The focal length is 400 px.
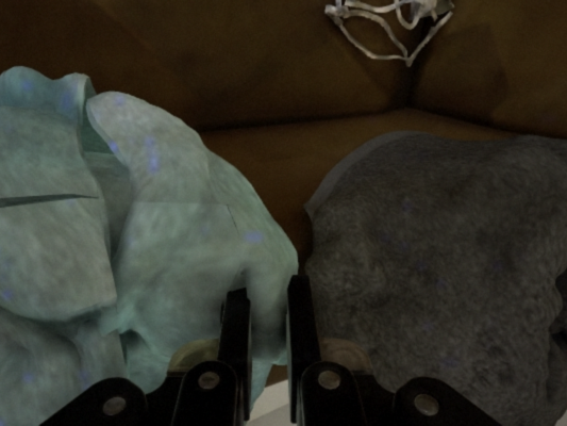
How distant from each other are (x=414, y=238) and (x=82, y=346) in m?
0.141

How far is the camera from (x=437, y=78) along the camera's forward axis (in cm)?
51.6

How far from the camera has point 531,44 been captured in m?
0.399

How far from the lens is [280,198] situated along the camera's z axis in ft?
0.841

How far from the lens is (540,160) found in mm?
181

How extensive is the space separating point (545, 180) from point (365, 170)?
0.291 feet

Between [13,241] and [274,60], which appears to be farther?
[274,60]

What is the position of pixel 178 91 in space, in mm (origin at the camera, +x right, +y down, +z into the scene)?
(-99, -114, 370)

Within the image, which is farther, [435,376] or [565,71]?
[565,71]

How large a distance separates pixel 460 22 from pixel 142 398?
1.711 feet

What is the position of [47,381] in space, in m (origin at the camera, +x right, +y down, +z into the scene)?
(-0.064, 0.046, 0.106)

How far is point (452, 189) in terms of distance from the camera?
19.0 centimetres

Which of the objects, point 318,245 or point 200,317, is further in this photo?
point 318,245

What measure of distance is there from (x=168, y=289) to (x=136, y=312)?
1.2 centimetres

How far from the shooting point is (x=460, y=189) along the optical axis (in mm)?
186

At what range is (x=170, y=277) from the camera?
0.110m

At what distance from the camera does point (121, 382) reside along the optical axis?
0.082 m

